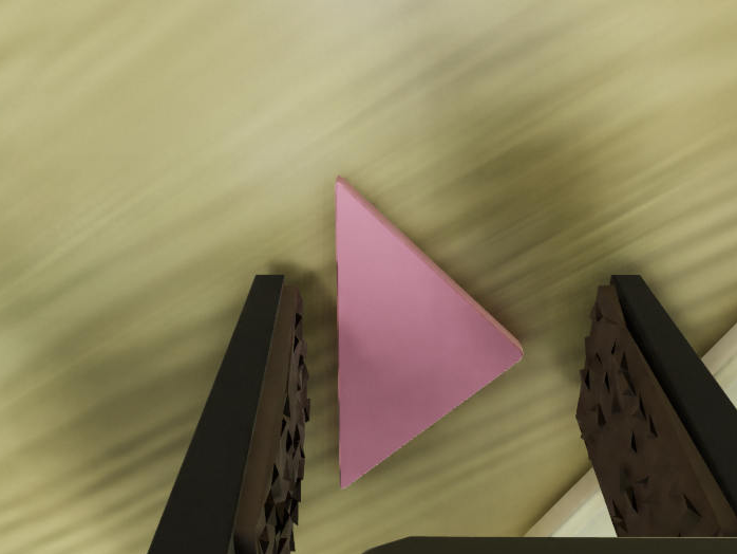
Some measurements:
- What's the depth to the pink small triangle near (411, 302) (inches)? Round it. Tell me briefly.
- That's 5 inches.
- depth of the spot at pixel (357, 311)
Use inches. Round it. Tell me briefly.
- Close to 5 inches.
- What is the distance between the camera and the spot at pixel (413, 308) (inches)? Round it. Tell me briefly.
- I'd say 5 inches.
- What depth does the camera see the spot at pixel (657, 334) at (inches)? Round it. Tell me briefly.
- Estimated at 4 inches.
